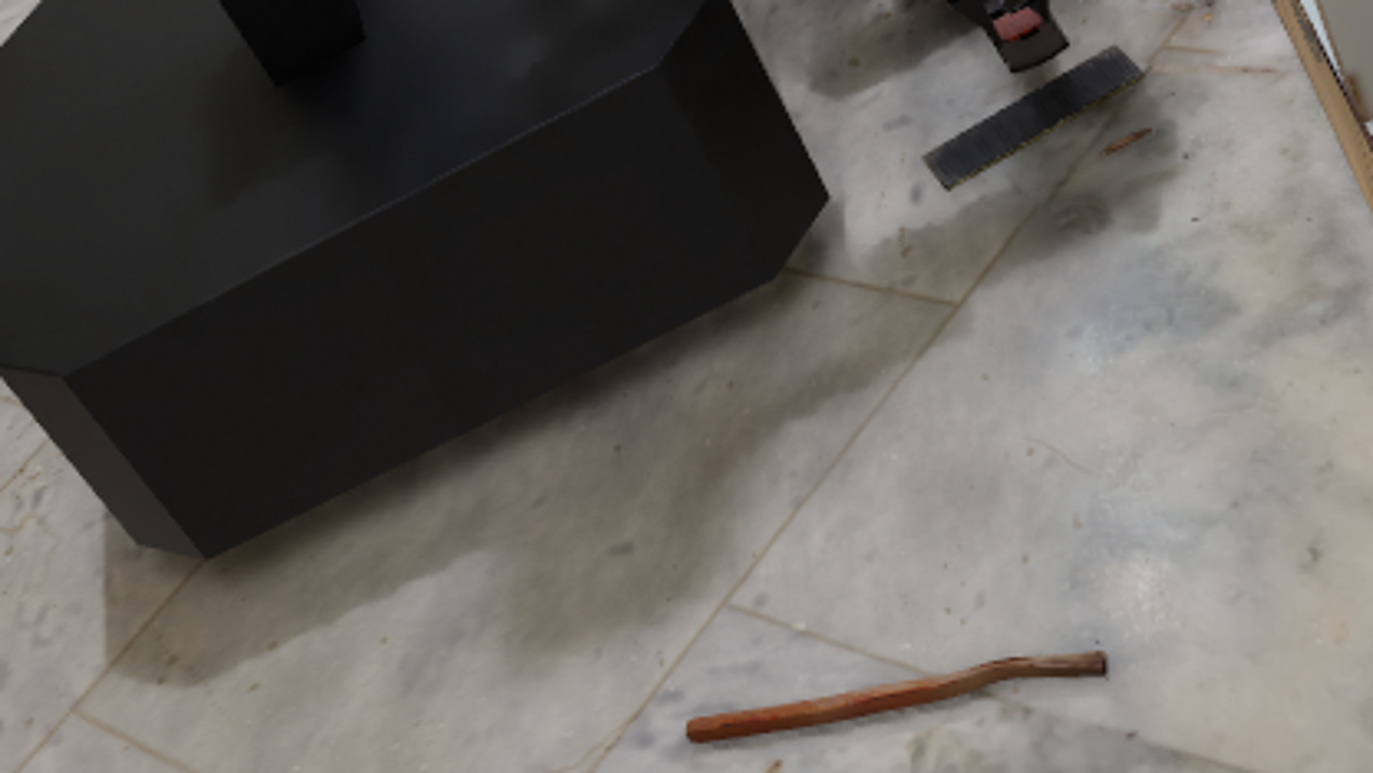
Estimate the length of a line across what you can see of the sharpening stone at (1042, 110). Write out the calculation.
Actual size ~ 16.6 cm
Edge pixels: (934, 173), (1131, 59)
Size in pixels = sqrt((1131 - 934)**2 + (173 - 59)**2) = 228 px
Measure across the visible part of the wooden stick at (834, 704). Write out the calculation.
Actual size ~ 27.1 cm
Edge pixels: (686, 730), (1108, 657)
Size in pixels = sqrt((1108 - 686)**2 + (730 - 657)**2) = 428 px
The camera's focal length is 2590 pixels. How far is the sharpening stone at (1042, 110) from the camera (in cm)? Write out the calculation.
Distance from the camera = focal length * actual size / size in pixels = 2590 * 16.6 / 228 = 188.6 cm
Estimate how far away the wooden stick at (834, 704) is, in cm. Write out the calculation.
Distance from the camera = focal length * actual size / size in pixels = 2590 * 27.1 / 428 = 164.0 cm
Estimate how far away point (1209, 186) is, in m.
1.80
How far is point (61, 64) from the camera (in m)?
2.23
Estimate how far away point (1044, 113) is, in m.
1.93
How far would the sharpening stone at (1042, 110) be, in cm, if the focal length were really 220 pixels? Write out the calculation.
Distance from the camera = focal length * actual size / size in pixels = 220 * 16.6 / 228 = 16.0 cm
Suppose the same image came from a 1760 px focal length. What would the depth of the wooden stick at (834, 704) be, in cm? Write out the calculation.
Distance from the camera = focal length * actual size / size in pixels = 1760 * 27.1 / 428 = 111.4 cm
